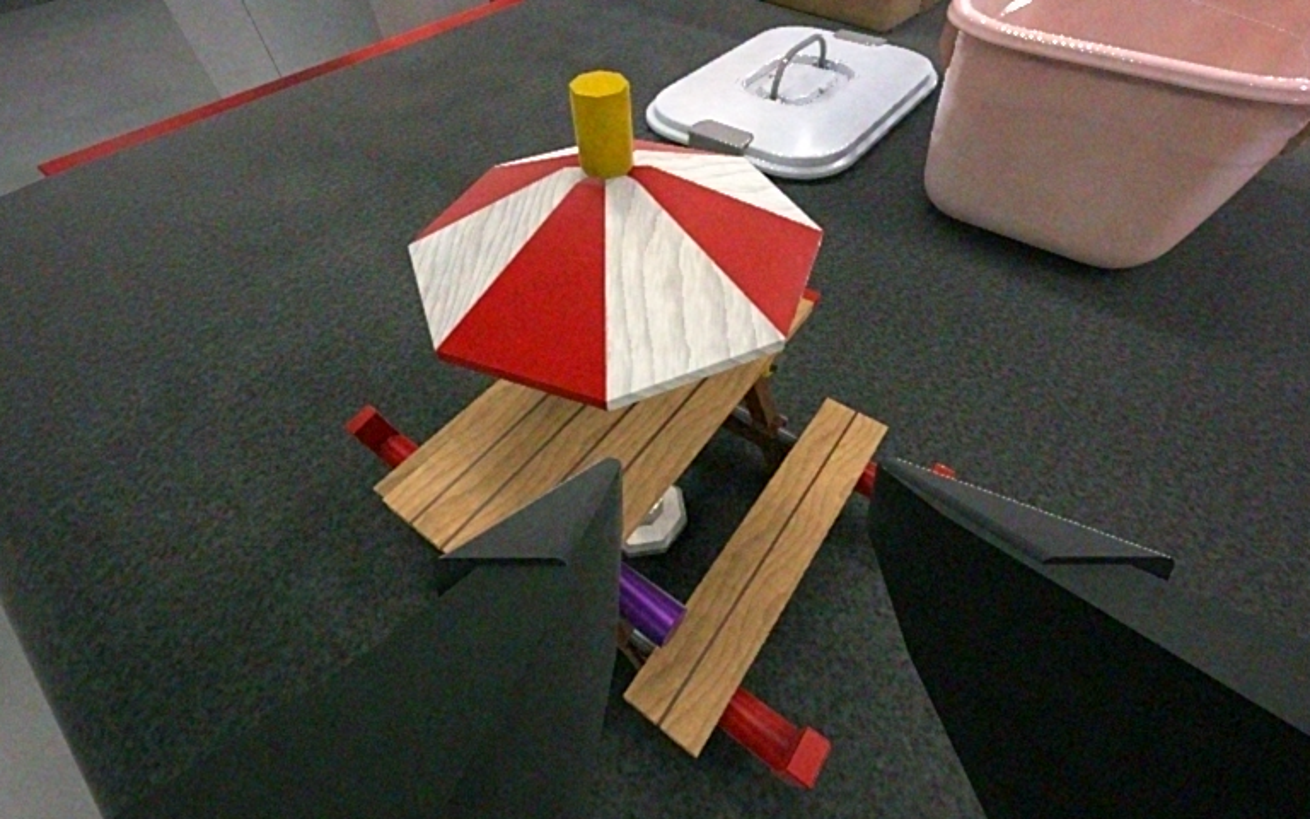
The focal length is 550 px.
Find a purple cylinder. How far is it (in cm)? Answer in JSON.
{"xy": [650, 601], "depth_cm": 17.5}
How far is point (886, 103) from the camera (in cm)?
55.1
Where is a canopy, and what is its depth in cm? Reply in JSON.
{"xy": [562, 278], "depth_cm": 13.3}
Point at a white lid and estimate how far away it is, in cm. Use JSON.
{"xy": [833, 108], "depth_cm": 54.0}
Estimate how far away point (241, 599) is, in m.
0.28
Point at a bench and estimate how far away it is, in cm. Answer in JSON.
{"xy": [763, 579], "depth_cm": 21.7}
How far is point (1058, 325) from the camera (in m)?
0.38
